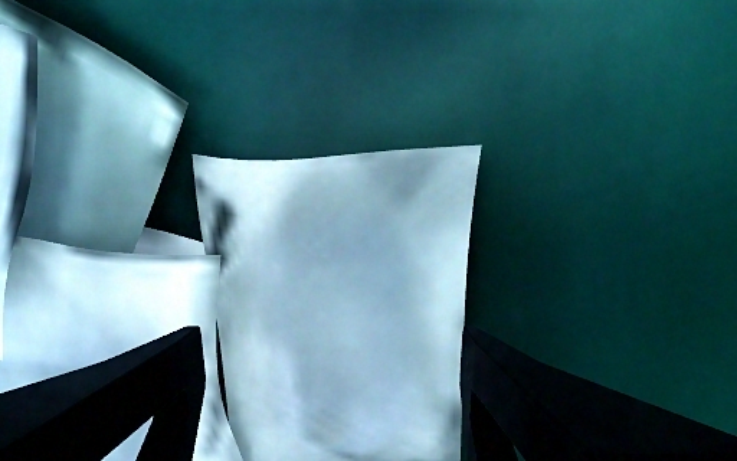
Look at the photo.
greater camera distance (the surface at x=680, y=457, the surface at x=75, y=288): the surface at x=75, y=288
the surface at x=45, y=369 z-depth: 14.3 cm
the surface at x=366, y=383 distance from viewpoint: 16.2 cm
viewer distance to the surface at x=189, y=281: 14.5 cm
